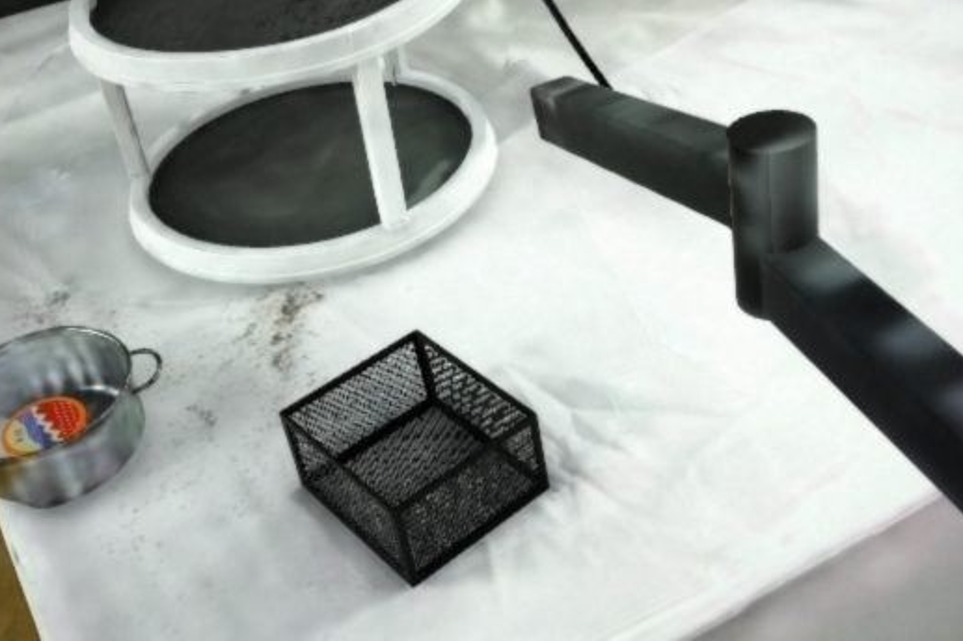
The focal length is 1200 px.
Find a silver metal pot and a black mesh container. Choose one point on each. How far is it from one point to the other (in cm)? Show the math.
Silver metal pot: at (90, 381), depth ≈ 80.6 cm
Black mesh container: at (289, 423), depth ≈ 67.2 cm
Difference across the image ≈ 15.3 cm
Depth difference = 80.6 − 67.2 = 13.4 cm
Straight-line distance = √(difference across the image² + depth difference²) = √(15.3² + 13.4²) = 20.3 cm
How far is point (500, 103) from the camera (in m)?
1.069
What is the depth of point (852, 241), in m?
0.836
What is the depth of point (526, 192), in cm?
94.3
